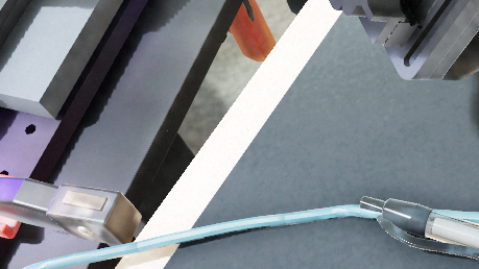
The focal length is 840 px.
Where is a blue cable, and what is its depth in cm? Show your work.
Pixel: (134, 250)
Edges: (39, 261), (367, 209)
Size in pixels = sqrt((367 - 39)^2 + (261 - 209)^2) = 332 px
Actual size ≈ 12.8 cm
Depth = focal length * actual size / size in pixels = 840 * 12.8 / 332 = 32.4 cm
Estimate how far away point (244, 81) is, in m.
1.32
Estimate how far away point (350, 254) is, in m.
0.31
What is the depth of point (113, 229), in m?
0.33
